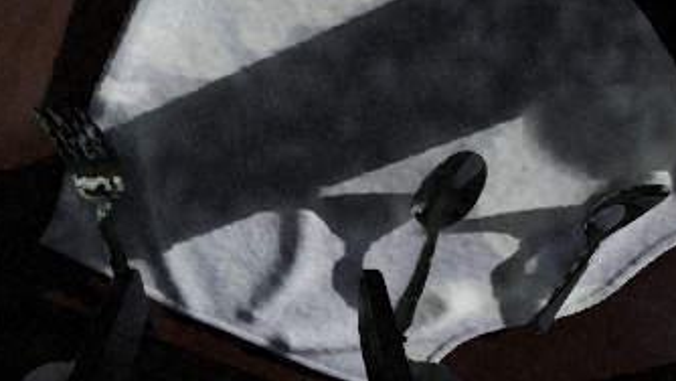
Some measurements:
The spoon at (x=462, y=187) lies at roughly 21.0 cm from the camera.
Looking at the surface at (x=290, y=159) and the surface at (x=500, y=17), the one further back is the surface at (x=290, y=159).
The silver utensil at (x=86, y=173) appears at a camera distance of 18.0 cm.
Seen from the camera, the surface at (x=652, y=90) lies at a depth of 19.2 cm.
In this image, the depth of the surface at (x=527, y=193) is roughly 22.6 cm.
The Euclidean distance from the surface at (x=195, y=118) to the spoon at (x=462, y=187) measures 13.6 cm.
The picture puts the surface at (x=195, y=118) at a depth of 17.3 cm.
The camera is separated from the surface at (x=527, y=236) by 24.5 cm.
